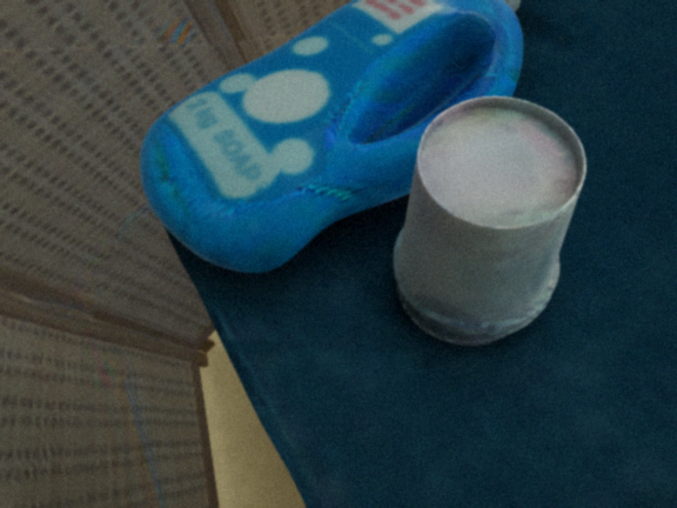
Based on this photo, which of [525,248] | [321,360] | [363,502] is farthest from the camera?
[321,360]

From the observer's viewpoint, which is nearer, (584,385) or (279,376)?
(584,385)

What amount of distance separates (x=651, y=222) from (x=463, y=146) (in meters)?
0.146

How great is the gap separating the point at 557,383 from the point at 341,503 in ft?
0.378

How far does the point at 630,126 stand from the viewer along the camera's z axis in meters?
0.227

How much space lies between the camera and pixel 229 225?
18.2 cm

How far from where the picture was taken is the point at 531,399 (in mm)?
178

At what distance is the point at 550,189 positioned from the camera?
112 mm

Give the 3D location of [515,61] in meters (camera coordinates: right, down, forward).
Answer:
(0.093, -0.102, 0.202)

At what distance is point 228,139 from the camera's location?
7.64 inches

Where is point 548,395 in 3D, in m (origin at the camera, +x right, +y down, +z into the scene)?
(0.097, 0.066, 0.177)

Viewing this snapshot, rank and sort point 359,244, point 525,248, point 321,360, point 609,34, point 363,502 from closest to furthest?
point 525,248 → point 363,502 → point 321,360 → point 359,244 → point 609,34

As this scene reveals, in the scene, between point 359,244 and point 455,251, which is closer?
point 455,251

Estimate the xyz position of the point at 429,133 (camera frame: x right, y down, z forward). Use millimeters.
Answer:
(30, -40, 127)

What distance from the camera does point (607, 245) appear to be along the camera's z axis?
7.90 inches

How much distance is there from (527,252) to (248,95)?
164 millimetres

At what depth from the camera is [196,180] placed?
7.46 inches

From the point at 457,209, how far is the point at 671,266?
0.151 meters

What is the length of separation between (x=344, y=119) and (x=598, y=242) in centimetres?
14.8

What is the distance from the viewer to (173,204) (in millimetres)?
194

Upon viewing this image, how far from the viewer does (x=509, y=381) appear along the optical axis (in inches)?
7.20

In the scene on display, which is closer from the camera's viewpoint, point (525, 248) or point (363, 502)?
point (525, 248)
